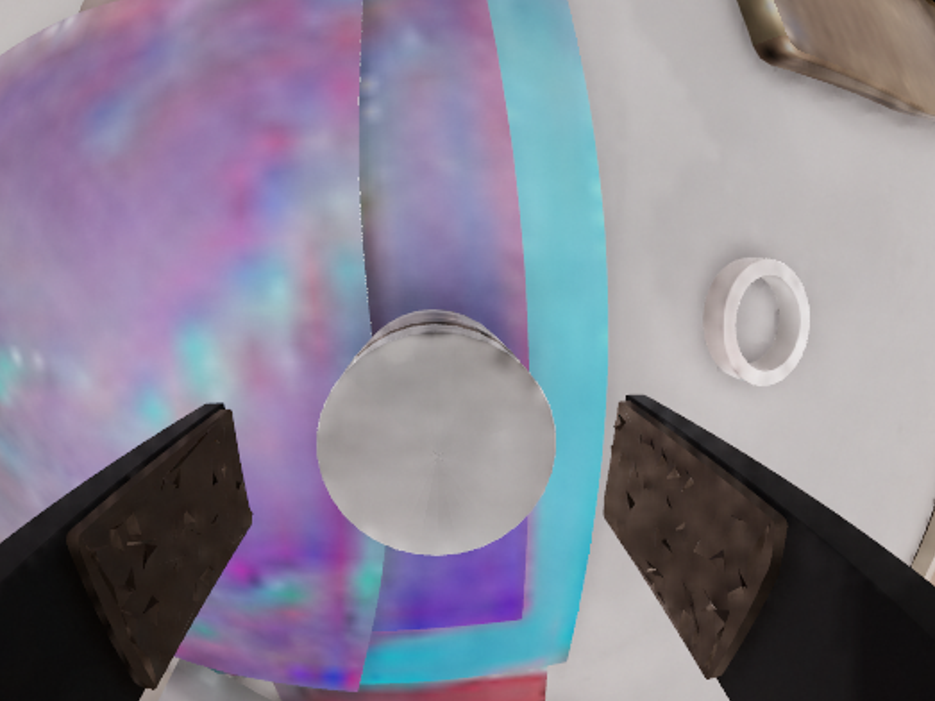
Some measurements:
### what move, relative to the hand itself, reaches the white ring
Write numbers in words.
right by four inches, then up by one inch, then forward by two inches

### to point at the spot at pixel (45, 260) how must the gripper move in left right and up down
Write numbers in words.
left by six inches, then up by two inches

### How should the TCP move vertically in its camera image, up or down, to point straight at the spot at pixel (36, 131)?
up

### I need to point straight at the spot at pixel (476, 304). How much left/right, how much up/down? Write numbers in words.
right by one inch, then up by one inch

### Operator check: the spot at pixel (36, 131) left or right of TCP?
left

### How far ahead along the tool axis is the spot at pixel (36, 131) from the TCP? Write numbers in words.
two inches

